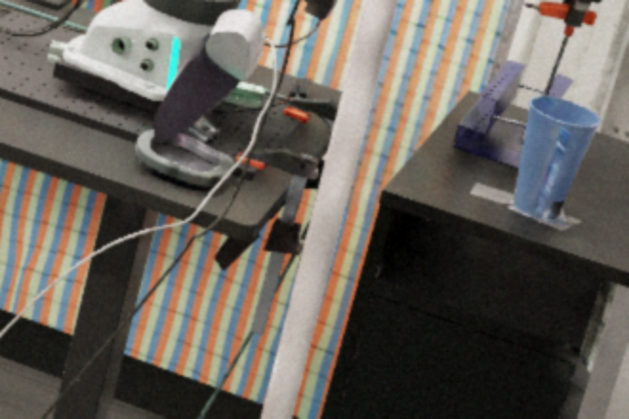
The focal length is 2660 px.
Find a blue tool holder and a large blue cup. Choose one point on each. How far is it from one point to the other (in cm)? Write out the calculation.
Blue tool holder: at (486, 136), depth ≈ 352.8 cm
Large blue cup: at (555, 151), depth ≈ 323.8 cm
Difference in the image plane ≈ 4.9 cm
Depth difference = 352.8 - 323.8 = 29.0 cm
Total distance = √(difference in the image plane² + depth difference²) = √(4.9² + 29.0²) = 29.4 cm
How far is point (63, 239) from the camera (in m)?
4.678
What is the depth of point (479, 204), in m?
3.279
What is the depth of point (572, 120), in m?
3.301
